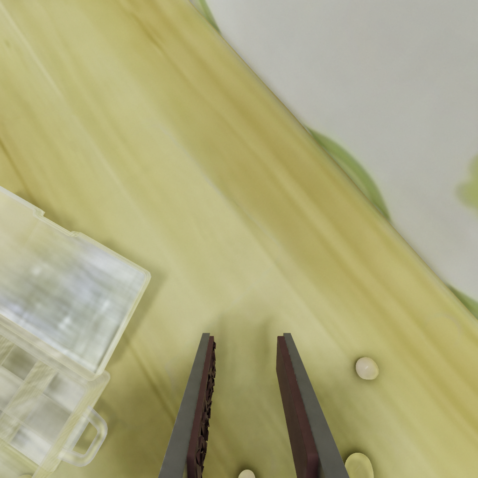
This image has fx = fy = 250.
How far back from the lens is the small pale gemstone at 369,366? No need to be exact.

Around 16 cm.

